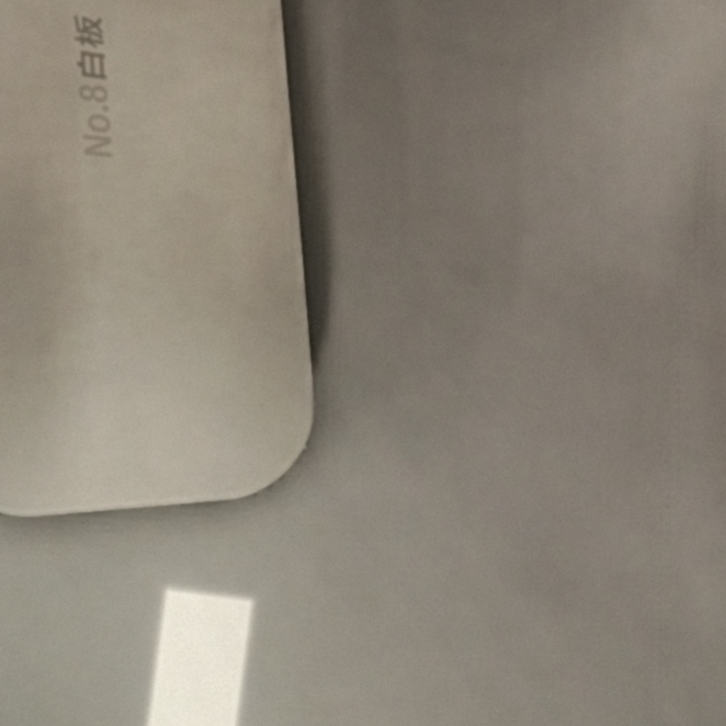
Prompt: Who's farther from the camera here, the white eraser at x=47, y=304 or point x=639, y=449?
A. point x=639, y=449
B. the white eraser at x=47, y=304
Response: A.

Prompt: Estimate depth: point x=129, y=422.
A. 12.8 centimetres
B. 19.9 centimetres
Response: B.

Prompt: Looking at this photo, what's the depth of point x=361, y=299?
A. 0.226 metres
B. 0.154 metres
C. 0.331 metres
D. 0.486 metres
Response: A.

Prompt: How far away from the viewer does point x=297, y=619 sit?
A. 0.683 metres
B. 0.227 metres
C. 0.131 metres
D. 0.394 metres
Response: B.

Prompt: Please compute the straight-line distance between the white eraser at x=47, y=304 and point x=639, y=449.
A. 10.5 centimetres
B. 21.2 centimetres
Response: A.

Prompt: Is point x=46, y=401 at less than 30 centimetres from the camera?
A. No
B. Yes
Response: B.

